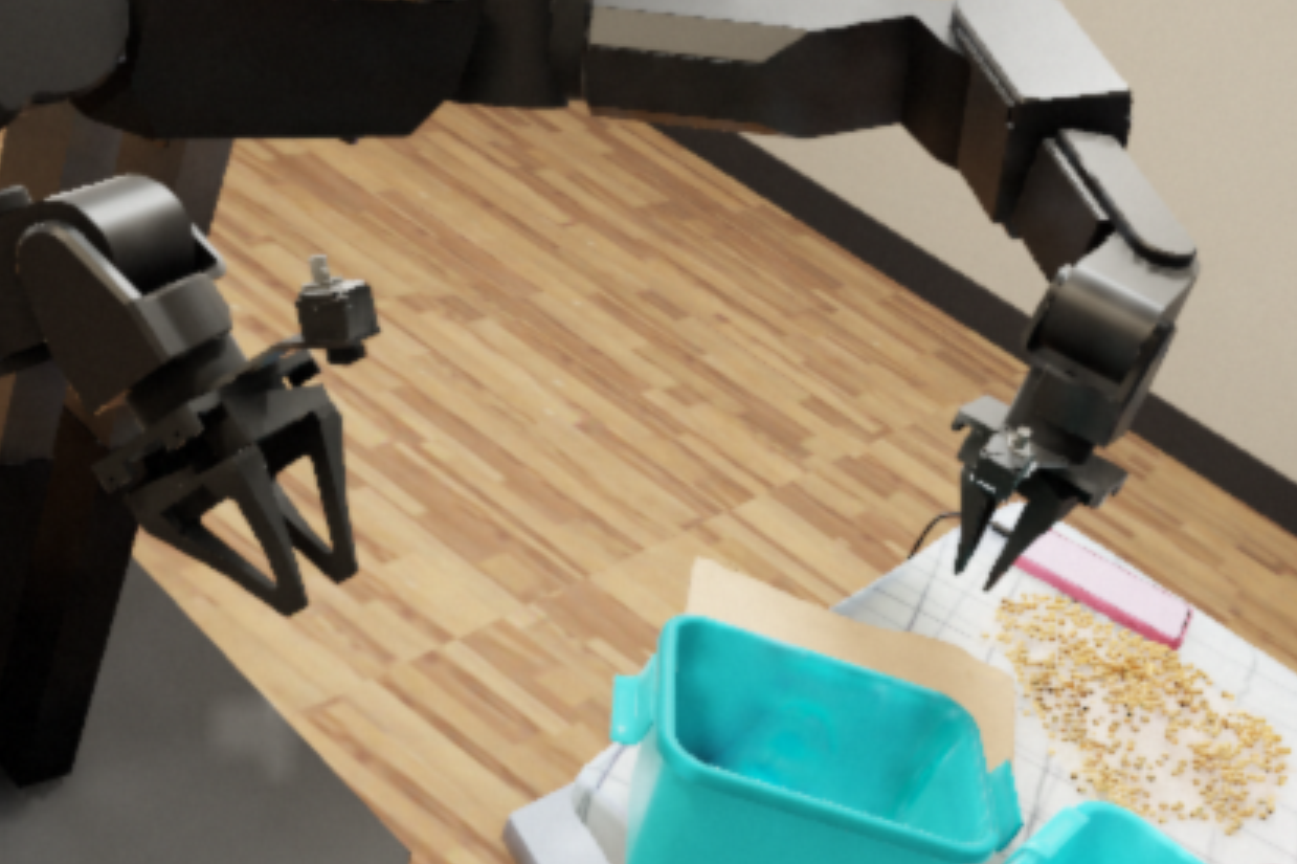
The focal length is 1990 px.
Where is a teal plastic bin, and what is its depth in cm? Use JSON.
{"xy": [764, 805], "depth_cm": 101.2}
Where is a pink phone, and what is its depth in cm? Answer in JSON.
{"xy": [1166, 614], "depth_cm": 156.2}
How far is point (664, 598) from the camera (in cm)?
280.6
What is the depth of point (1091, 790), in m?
1.325
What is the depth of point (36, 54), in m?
1.089
